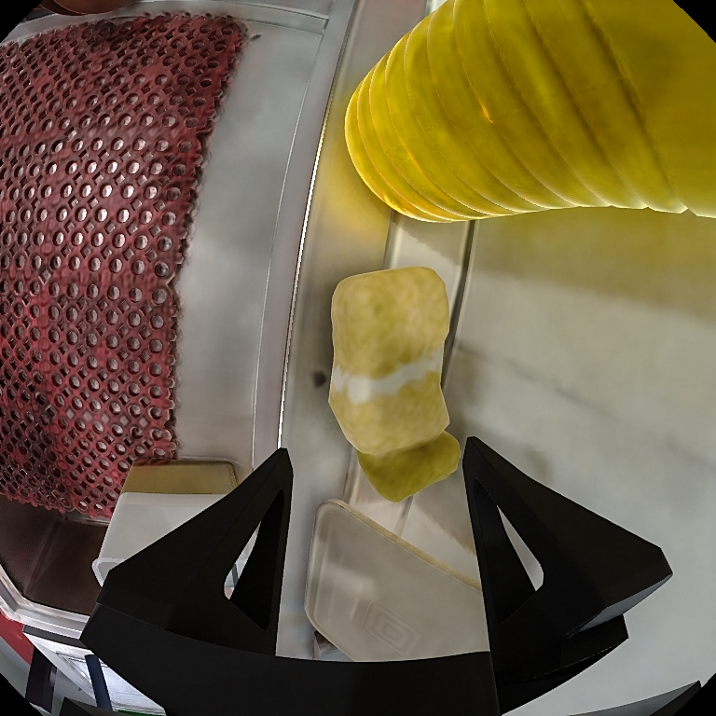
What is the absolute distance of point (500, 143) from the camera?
2.46 inches

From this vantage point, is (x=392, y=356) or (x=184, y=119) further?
(x=184, y=119)

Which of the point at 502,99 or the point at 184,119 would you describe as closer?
the point at 502,99

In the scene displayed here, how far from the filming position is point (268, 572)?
85 millimetres

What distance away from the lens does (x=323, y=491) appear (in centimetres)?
18.4

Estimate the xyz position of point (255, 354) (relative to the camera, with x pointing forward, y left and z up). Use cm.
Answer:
(31.3, 10.1, 0.3)

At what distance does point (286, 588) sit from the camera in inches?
7.85

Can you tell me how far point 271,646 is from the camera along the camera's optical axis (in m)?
0.072

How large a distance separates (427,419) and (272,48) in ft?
1.223

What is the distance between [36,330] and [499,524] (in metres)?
0.401

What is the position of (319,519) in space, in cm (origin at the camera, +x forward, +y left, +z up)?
(17.6, 2.3, -9.5)

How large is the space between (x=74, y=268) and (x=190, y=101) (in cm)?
19.2

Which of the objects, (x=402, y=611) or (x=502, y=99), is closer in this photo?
(x=502, y=99)

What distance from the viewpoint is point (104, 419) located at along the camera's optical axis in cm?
26.3

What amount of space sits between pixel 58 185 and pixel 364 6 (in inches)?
11.74

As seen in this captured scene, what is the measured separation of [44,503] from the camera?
0.248 m

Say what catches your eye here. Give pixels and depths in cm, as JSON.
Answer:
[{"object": "red perforated mat", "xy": [126, 422], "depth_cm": 27.3}, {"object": "yellow sponge", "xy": [377, 360], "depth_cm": 12.2}]

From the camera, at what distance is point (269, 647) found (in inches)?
2.80
